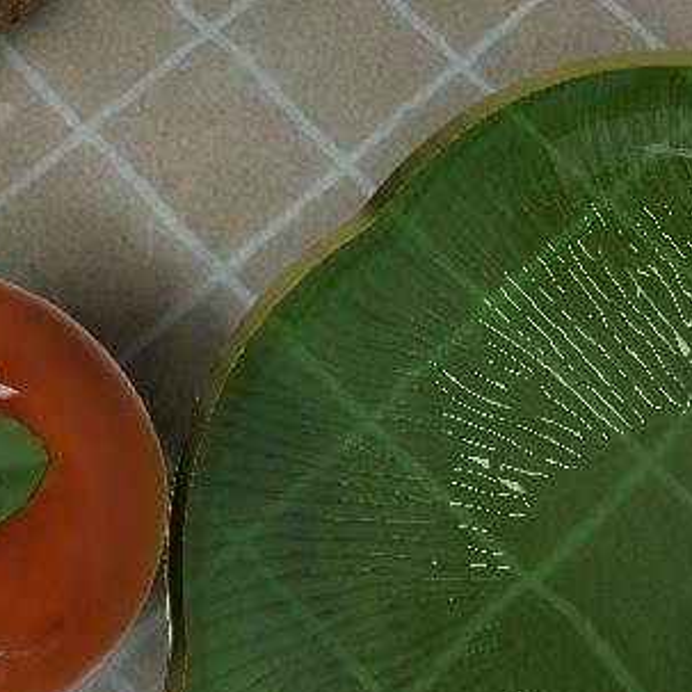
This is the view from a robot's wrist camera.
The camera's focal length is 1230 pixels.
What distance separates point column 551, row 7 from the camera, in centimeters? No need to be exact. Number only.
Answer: 31
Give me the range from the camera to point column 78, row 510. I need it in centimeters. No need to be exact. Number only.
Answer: 21
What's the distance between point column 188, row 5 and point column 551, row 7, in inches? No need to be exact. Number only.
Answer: 4
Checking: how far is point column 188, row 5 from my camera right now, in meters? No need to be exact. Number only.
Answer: 0.30
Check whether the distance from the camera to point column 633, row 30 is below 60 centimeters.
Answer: yes
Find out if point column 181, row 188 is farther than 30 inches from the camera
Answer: no
